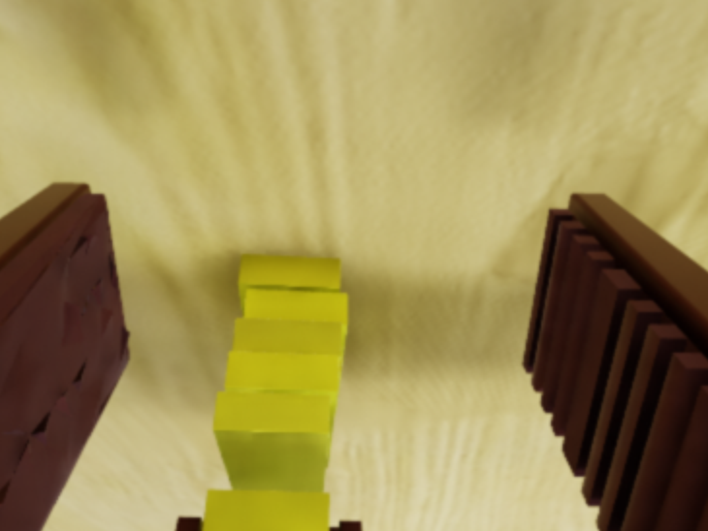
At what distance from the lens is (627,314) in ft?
0.172

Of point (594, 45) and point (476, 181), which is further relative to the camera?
point (476, 181)

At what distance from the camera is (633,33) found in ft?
0.303

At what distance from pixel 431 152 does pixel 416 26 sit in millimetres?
24

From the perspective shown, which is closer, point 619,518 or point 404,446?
point 619,518

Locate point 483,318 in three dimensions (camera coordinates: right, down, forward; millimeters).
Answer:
(31, 13, 156)

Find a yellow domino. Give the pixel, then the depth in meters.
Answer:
(282, 458), 0.125 meters

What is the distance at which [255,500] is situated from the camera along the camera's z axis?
0.106 m

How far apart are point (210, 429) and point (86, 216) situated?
164mm

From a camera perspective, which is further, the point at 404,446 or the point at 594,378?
the point at 404,446

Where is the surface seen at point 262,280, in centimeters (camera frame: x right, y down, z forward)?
(-1.8, 0.3, 13.1)

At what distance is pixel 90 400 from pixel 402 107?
0.063 meters

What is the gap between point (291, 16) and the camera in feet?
0.298

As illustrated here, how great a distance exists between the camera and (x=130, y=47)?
0.311 ft

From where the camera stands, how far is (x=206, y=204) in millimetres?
123

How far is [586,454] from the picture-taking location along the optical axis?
0.061 meters

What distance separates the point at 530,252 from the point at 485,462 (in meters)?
0.134

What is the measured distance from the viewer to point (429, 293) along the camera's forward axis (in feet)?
0.483
